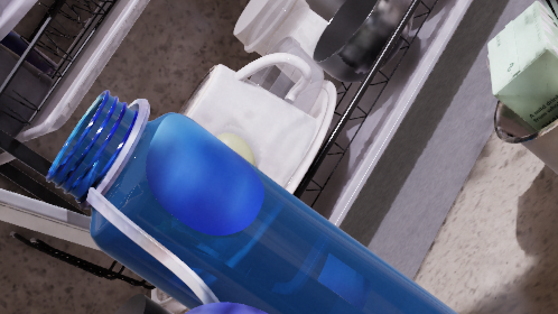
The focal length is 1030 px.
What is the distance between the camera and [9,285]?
0.994 metres

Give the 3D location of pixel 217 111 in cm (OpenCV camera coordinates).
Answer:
(-5.1, -3.8, 86.1)

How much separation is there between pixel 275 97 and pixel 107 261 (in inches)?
10.40

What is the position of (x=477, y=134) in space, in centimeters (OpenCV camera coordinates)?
(16.1, -1.9, 83.2)

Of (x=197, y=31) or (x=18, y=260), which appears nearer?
(x=18, y=260)

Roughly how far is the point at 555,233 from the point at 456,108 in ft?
0.852

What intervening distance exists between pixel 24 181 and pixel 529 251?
1.709 feet

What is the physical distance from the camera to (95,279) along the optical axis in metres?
1.024

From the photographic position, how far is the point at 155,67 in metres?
1.059

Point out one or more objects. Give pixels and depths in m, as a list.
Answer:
- blue water bottle (252,231): 0.576 m

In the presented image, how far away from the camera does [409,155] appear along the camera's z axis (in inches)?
36.26

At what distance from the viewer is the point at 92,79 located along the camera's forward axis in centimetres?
80.8

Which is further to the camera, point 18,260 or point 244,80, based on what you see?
point 18,260

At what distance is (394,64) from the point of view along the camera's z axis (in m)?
0.980

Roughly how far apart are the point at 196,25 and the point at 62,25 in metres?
0.138

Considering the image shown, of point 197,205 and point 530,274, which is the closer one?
point 197,205

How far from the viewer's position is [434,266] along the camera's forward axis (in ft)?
2.505

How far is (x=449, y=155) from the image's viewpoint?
851 millimetres
